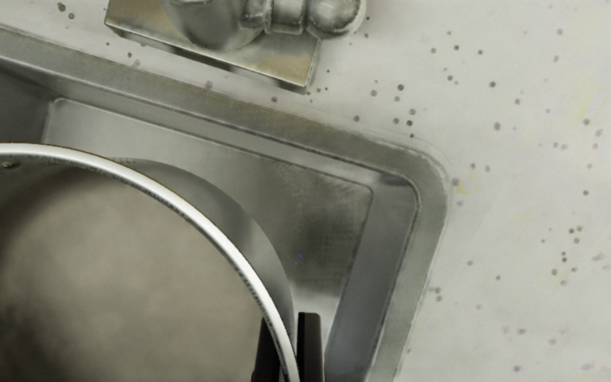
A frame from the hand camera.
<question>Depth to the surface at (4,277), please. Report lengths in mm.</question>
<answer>About 164 mm from the camera.</answer>
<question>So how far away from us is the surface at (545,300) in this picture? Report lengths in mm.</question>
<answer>215 mm from the camera.</answer>
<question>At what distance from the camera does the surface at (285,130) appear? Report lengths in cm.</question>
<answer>That's 20.4 cm.</answer>
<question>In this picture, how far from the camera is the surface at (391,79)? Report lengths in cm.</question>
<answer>It's 20.5 cm away.</answer>
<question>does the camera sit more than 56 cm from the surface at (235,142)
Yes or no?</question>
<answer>No.</answer>
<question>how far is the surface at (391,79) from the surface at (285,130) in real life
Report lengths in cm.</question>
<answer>I get 5.5 cm.</answer>
